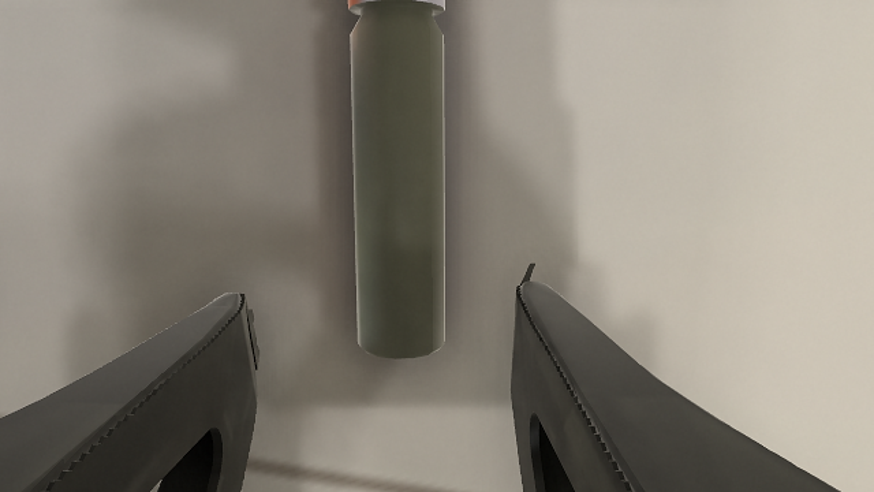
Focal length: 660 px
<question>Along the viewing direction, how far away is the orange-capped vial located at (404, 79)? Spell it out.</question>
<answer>Ninety-seven millimetres</answer>
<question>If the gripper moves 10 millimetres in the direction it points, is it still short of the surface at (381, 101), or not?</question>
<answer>Yes</answer>
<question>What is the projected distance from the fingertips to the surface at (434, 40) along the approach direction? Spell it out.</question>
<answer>Twenty-seven millimetres</answer>
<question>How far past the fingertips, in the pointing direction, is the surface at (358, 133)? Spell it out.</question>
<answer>Twenty-one millimetres</answer>
